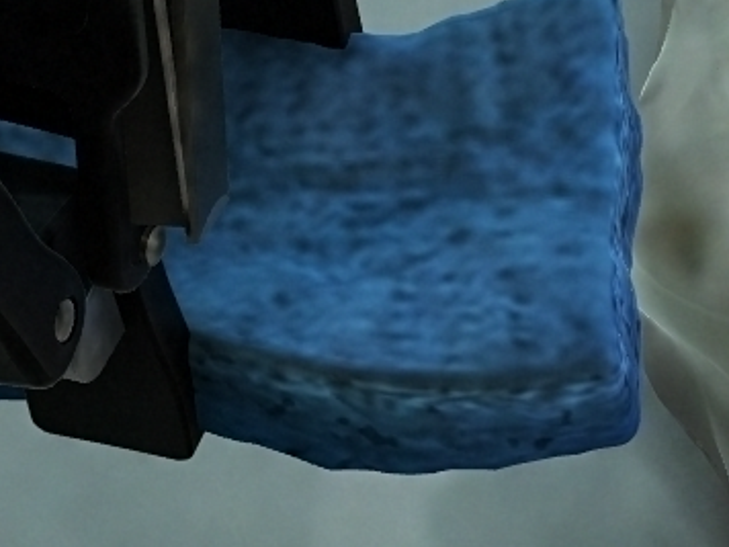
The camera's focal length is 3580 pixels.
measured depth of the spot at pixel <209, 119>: 39 cm
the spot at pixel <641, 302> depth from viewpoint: 56 cm
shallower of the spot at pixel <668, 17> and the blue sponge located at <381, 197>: the blue sponge located at <381, 197>
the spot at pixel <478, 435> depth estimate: 42 cm
